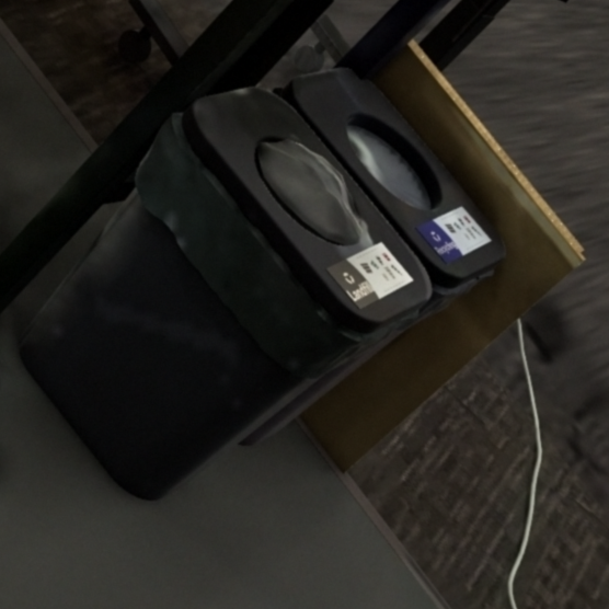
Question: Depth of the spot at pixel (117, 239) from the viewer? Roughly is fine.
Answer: Around 2.8 m

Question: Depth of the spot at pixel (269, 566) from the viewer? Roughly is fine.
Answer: Around 3.0 m

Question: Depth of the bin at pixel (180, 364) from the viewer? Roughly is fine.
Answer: Around 2.8 m

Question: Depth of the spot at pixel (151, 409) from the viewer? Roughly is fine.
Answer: Around 2.8 m

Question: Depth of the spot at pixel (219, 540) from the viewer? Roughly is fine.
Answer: Around 3.0 m

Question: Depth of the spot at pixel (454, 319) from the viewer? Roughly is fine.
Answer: Around 3.2 m

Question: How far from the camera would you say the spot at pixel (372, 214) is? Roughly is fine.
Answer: Around 2.9 m

